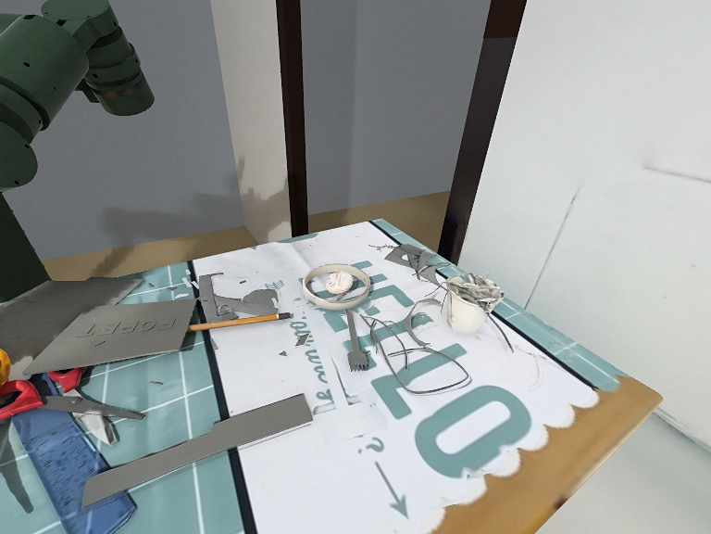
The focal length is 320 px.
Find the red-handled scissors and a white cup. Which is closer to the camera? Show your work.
Red-handled scissors: pixel (29, 395), depth ≈ 26.2 cm
White cup: pixel (462, 310), depth ≈ 33.8 cm
Depths: 26.2 < 33.8
Closer to the camera: red-handled scissors
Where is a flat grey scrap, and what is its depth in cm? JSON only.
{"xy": [234, 306], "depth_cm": 38.1}
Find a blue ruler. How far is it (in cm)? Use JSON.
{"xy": [66, 463], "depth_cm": 22.9}
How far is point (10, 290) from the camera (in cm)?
70.0
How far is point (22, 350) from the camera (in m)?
0.309
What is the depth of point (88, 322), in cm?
33.9
